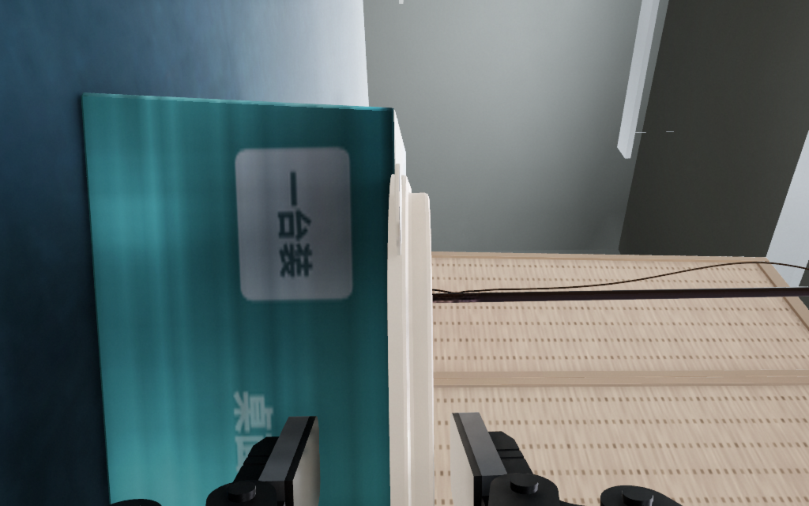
In the camera picture, the jaws need to travel toward point (x=241, y=301) by going up.
The gap between the jaw tips and point (x=100, y=231) is about 9.6 centimeters.
The horizontal and vertical correction to target point (x=208, y=380) is 4.8 centimeters left and 1.3 centimeters up.
To be level with point (x=241, y=301), the gripper must still advance 2.3 centimeters.
